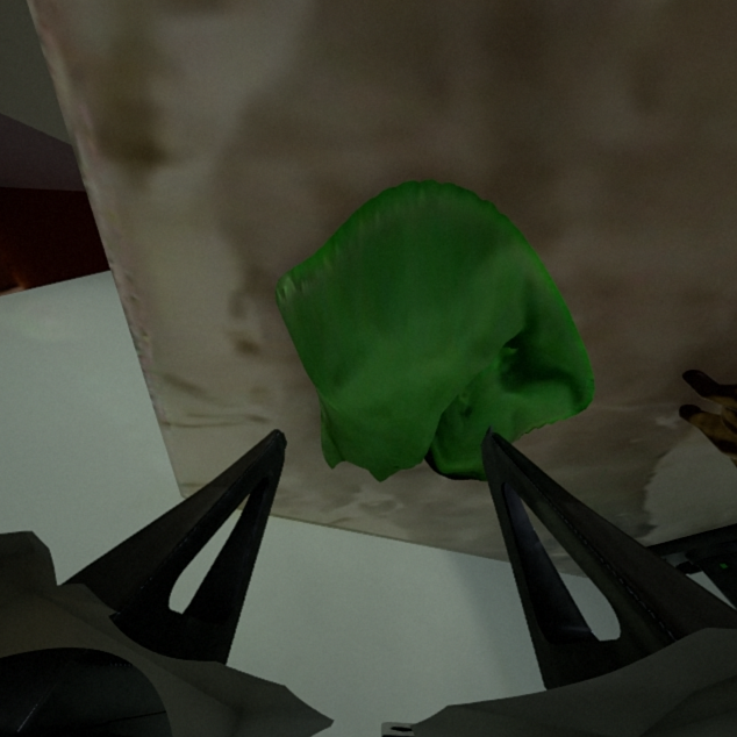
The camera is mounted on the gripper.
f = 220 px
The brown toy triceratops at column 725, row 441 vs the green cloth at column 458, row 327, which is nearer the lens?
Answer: The green cloth.
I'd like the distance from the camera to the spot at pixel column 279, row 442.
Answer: Around 100 mm.
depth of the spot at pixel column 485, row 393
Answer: Around 107 mm.
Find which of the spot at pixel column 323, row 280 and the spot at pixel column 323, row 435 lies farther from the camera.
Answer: The spot at pixel column 323, row 435.
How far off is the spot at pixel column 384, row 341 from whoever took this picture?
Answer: Around 91 mm.
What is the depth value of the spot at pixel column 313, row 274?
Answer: Around 97 mm.
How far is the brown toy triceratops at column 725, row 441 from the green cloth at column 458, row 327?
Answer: Around 186 mm.
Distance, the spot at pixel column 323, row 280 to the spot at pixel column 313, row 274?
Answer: Around 6 mm.
